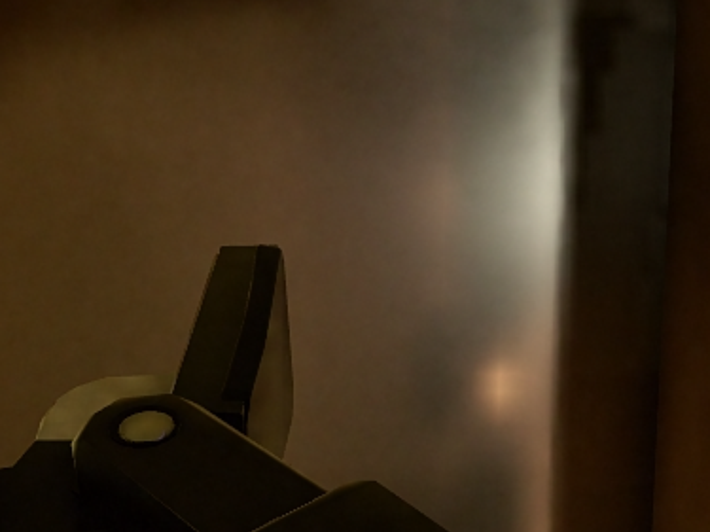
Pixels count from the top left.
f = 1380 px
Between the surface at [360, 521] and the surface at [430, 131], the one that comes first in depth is the surface at [360, 521].
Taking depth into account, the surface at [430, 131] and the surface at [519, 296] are 0.054 m apart.
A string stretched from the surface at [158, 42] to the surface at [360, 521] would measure 0.287 m.
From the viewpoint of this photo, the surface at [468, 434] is 0.397 m away.
